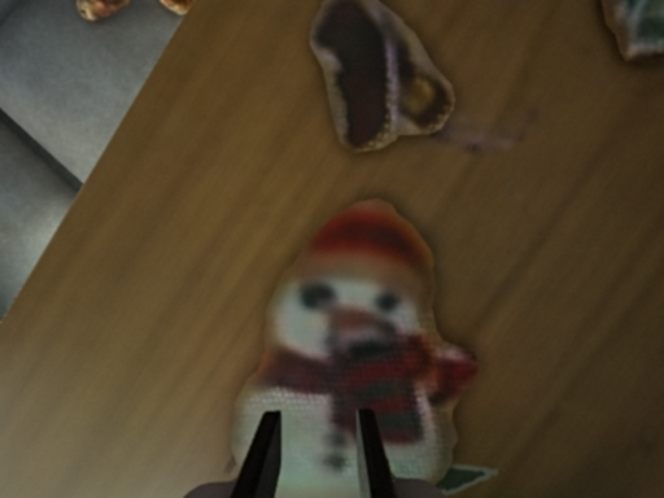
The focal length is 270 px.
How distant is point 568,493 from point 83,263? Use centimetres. 25.1 cm
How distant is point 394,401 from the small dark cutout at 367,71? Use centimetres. 14.8 cm
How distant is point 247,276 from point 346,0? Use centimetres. 13.0 cm
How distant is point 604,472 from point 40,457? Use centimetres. 26.6 cm
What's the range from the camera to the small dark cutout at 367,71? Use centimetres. 12.1 cm
